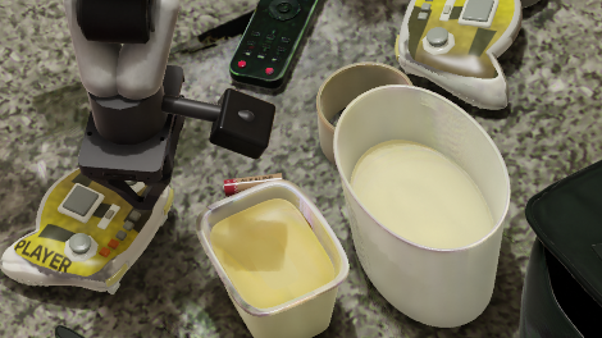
Operator: Tell me the width of the margarine tub located at x=265, y=273 in the real world. (Unit: feet)
Robot: My estimate is 0.3 feet.
Operator: Give me the depth of the margarine tub located at x=265, y=273. (Unit: feet)
Robot: I'd say 5.6 feet.
